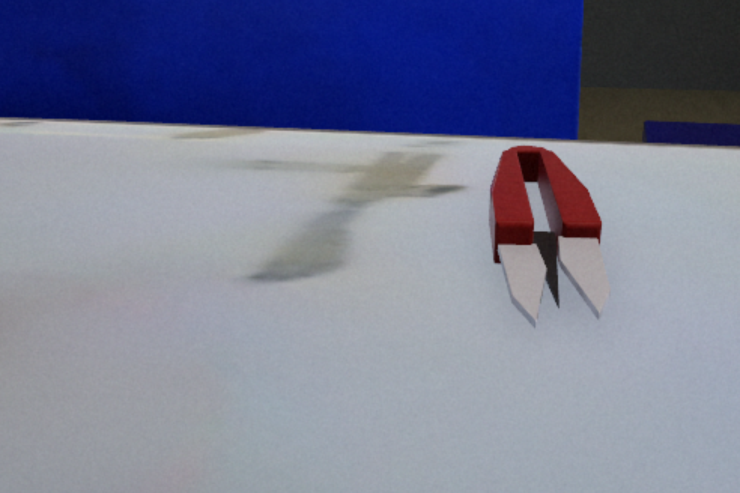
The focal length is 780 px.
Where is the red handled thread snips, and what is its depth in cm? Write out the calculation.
Pixel: (582, 256)
Endpoints: (491, 241), (601, 226)
Size in pixels = sqrt((601 - 491)^2 + (241 - 226)^2) = 111 px
Physical size ≈ 2.1 cm
Depth = focal length * physical size / size in pixels = 780 * 2.1 / 111 = 14.8 cm
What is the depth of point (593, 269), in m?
0.132
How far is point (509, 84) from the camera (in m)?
0.410
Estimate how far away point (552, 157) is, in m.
0.197
